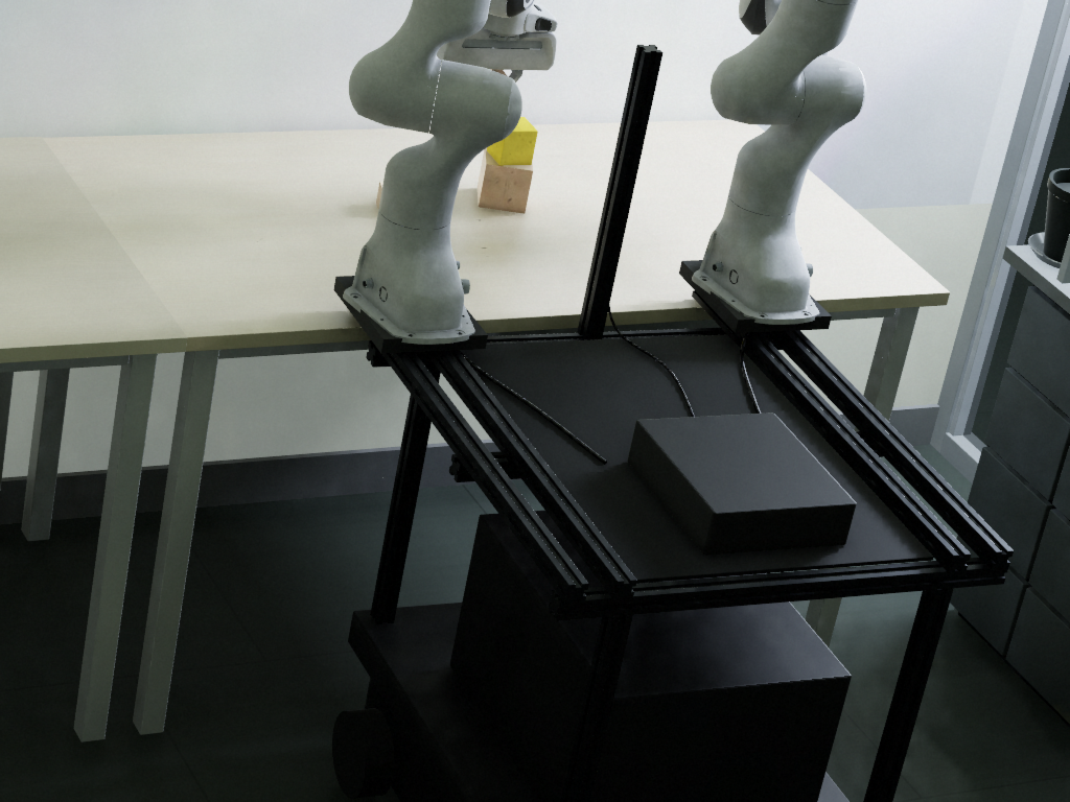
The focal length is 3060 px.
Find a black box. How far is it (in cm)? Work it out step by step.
Location: (777, 504)
Edge pixels: (649, 488), (834, 479)
Size in the image = √((834 - 649)² + (488 - 479)²) = 185 px
Real size ≈ 26.4 cm
Depth = focal length × real size / size in the image = 3060 × 26.4 / 185 = 436.7 cm
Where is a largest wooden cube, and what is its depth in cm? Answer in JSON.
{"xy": [514, 182], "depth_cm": 512.3}
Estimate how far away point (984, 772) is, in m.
5.280
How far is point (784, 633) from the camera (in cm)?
453.5
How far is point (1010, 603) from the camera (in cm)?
552.1
